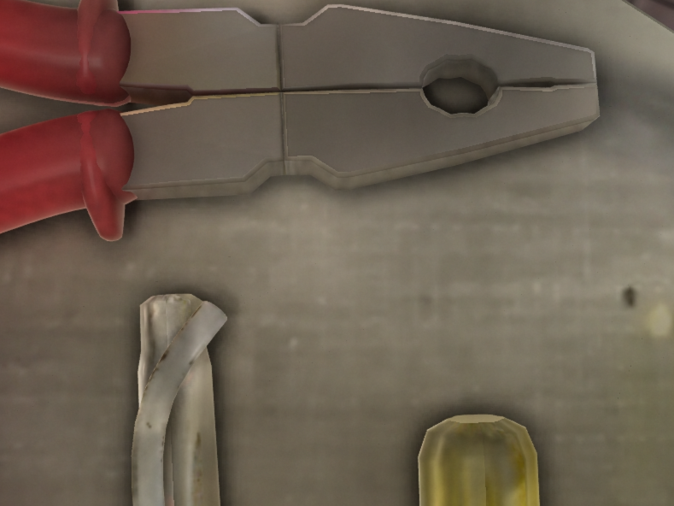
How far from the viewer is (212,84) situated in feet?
0.515

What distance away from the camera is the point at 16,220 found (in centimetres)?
15.7

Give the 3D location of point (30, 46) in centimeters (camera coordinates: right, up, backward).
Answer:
(-5.2, 3.5, -15.4)

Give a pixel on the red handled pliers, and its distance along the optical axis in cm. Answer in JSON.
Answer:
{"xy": [249, 84], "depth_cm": 15.7}

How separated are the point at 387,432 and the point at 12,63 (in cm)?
9.3

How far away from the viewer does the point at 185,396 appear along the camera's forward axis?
0.156m

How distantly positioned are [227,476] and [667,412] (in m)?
0.082

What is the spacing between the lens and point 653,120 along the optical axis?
16.9cm

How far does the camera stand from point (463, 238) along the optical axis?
0.551 ft

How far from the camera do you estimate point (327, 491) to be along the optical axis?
16.4 cm

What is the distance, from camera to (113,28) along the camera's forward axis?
155 millimetres

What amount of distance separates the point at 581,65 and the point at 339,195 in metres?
0.051

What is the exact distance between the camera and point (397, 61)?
158 millimetres

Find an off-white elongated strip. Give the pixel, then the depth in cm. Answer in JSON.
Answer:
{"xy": [171, 396], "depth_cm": 15.2}

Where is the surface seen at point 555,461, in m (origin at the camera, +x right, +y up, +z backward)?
(0.040, -0.038, -0.163)
